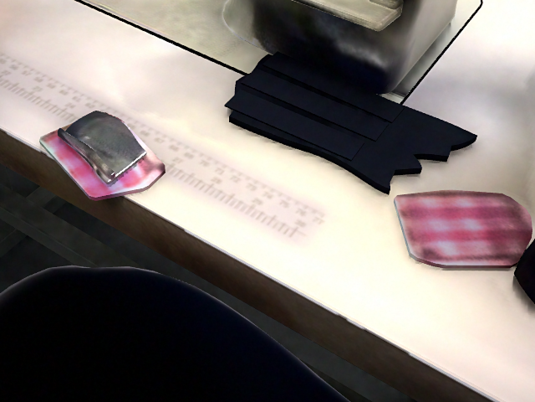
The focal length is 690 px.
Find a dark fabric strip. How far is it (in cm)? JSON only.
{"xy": [369, 126], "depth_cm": 38.1}
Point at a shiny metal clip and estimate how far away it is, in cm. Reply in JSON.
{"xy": [108, 139], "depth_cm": 36.3}
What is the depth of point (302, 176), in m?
0.362
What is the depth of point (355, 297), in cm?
31.1
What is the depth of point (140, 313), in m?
0.297
